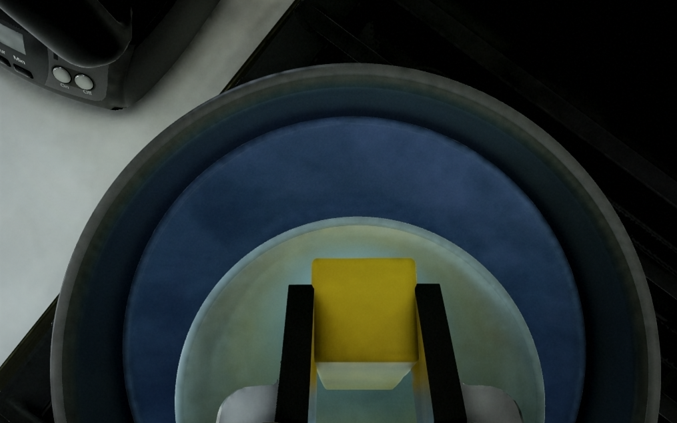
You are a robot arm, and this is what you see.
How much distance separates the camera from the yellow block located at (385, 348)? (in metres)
about 0.126 m
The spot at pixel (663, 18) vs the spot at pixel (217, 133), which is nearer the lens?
the spot at pixel (217, 133)
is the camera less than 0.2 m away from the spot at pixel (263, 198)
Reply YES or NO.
NO
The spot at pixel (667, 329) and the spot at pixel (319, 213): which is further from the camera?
the spot at pixel (667, 329)
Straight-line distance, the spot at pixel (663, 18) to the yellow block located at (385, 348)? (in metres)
about 0.204 m
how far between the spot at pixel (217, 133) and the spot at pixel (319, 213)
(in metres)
about 0.085 m
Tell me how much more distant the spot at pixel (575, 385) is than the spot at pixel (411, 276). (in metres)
about 0.058 m
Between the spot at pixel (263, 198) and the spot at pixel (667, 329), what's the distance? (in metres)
about 0.246 m
